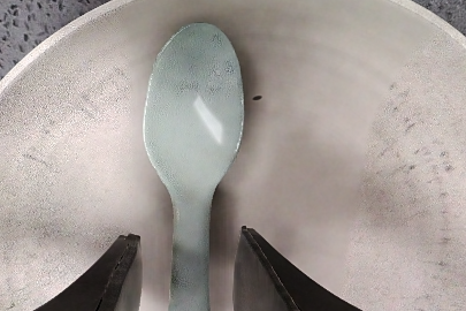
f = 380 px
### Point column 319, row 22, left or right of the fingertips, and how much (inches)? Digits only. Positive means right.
1.5

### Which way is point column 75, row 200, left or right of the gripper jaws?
left

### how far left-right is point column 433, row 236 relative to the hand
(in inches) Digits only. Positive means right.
3.6

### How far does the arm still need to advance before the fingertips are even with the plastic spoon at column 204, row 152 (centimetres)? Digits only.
1.6

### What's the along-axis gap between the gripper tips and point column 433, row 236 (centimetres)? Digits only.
1.4

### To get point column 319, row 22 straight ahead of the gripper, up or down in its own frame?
up

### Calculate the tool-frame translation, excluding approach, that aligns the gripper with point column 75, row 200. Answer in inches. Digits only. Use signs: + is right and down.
-1.6, -0.7

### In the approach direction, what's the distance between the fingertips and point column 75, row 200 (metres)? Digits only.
0.018

